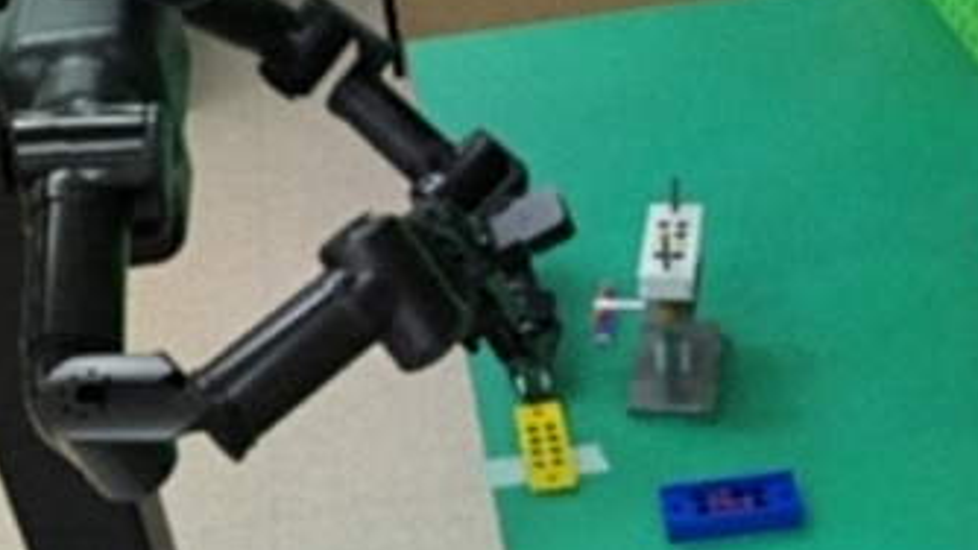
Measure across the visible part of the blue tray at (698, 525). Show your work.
True size ≈ 15.0 cm
Edges: (661, 515), (799, 498)
Size in pixels = √((799 − 661)² + (515 − 498)²) = 139 px
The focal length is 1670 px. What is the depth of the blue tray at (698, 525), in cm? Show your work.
Depth = focal length × true size / size in pixels = 1670 × 15.0 / 139 = 180.2 cm
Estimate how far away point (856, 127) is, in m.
2.451
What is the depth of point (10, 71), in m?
1.548
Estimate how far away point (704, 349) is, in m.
2.035
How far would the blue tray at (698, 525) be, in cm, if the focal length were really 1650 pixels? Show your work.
Depth = focal length × true size / size in pixels = 1650 × 15.0 / 139 = 178.1 cm
